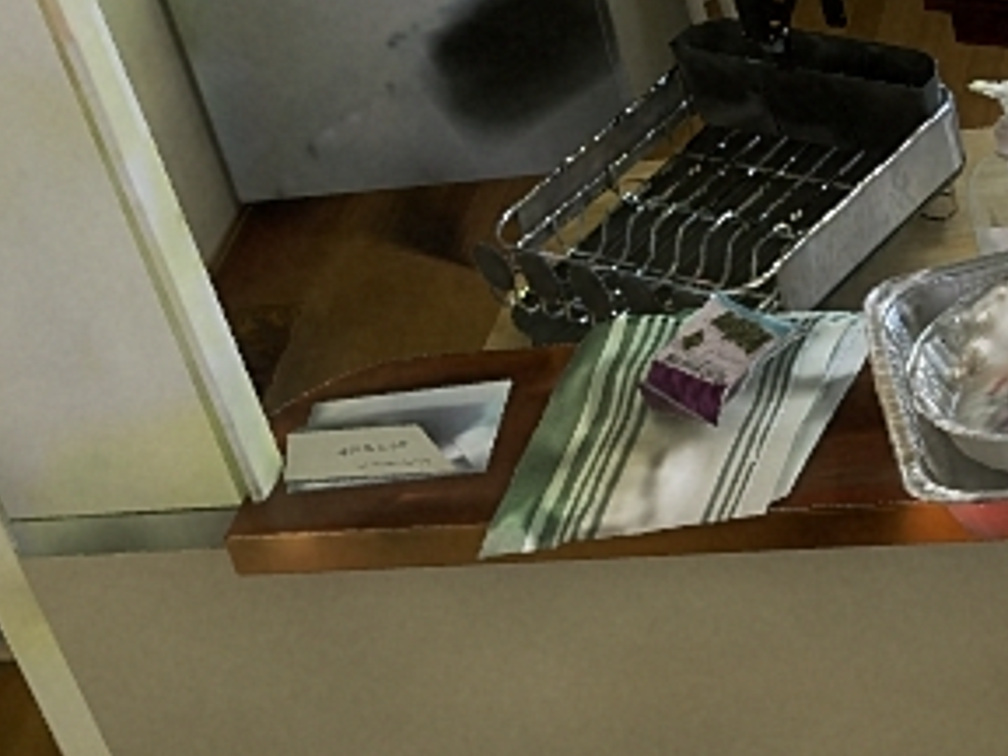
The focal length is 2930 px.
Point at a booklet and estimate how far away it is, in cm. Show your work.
Position in the image: (463, 418)
Endpoints: (287, 450), (499, 425)
Size in pixels = √((499 - 287)² + (450 - 425)²) = 213 px
Actual size ≈ 18.5 cm
Depth = focal length · actual size / size in pixels = 2930 · 18.5 / 213 = 254.5 cm
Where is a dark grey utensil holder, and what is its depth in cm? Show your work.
Position in the image: (841, 85)
Endpoints: (793, 139), (812, 32)
Size in pixels = √((812 - 793)² + (139 - 32)²) = 109 px
Actual size ≈ 10.5 cm
Depth = focal length · actual size / size in pixels = 2930 · 10.5 / 109 = 282.2 cm
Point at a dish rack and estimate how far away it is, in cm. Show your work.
Position in the image: (925, 162)
Endpoints: (518, 200), (951, 177)
Size in pixels = √((951 - 518)² + (200 - 177)²) = 434 px
Actual size ≈ 40.6 cm
Depth = focal length · actual size / size in pixels = 2930 · 40.6 / 434 = 274.1 cm
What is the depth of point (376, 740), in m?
2.586
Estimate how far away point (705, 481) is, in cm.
227.3
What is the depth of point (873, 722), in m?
2.420
